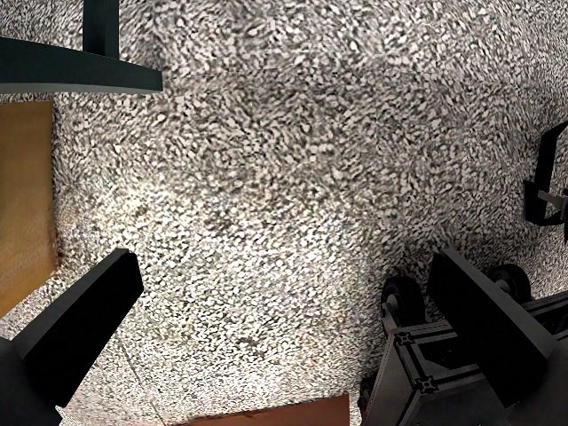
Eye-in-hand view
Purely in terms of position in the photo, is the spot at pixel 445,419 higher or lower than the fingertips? In the photo, the spot at pixel 445,419 appears lower than the fingertips.
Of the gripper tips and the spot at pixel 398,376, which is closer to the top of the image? The gripper tips are nearer the top of the image than the spot at pixel 398,376.
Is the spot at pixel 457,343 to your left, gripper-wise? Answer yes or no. No
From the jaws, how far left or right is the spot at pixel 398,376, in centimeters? Should be 15.8 centimeters right.
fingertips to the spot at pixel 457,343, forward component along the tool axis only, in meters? 0.225 meters ahead.
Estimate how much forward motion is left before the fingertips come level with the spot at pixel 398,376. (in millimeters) 186 millimeters forward.
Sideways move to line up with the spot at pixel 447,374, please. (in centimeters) For the spot at pixel 447,374: 21.3 centimeters right.
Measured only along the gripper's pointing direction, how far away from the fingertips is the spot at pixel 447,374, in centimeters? That'd be 15.3 centimeters.
